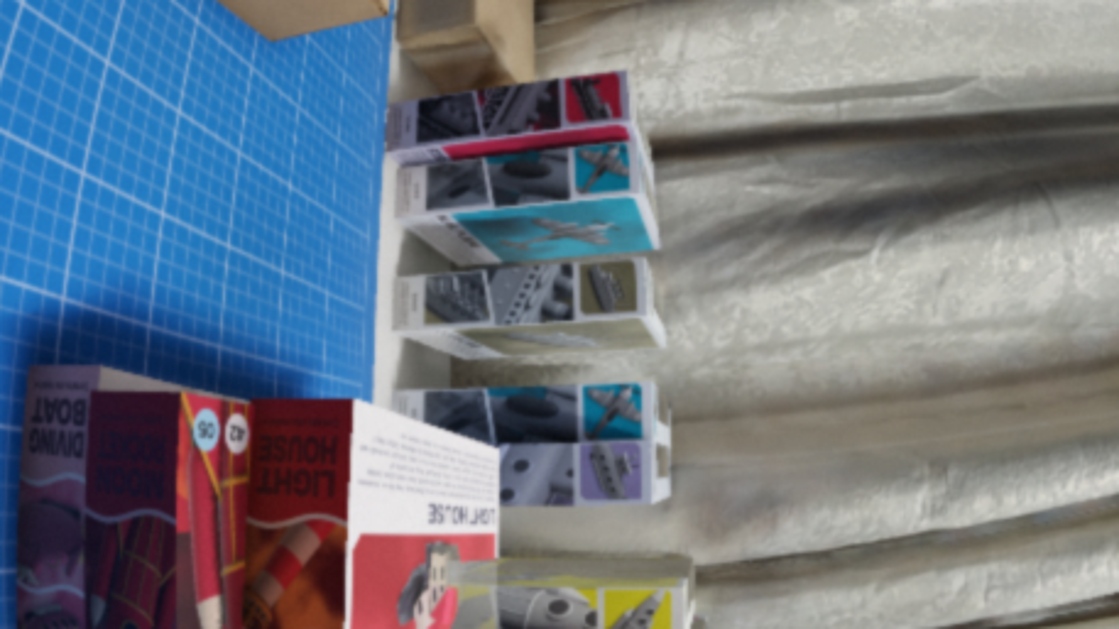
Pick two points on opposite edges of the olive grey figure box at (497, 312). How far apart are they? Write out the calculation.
Real size: about 19.6 cm
Edge pixels: (392, 320), (663, 302)
Size in the image = sqrt((663 - 392)^2 + (320 - 302)^2) = 272 px
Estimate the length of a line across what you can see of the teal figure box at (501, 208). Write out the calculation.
Real size: about 19.0 cm
Edge pixels: (394, 219), (653, 194)
Size in the image = sqrt((653 - 394)^2 + (219 - 194)^2) = 260 px
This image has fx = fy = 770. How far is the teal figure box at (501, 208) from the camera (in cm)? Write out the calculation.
Depth = focal length * real size / size in the image = 770 * 19.0 / 260 = 56.3 cm
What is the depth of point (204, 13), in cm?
34.5
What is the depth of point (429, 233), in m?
0.595
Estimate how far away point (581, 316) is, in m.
0.502
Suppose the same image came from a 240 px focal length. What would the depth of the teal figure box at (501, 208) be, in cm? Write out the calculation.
Depth = focal length * real size / size in the image = 240 * 19.0 / 260 = 17.5 cm
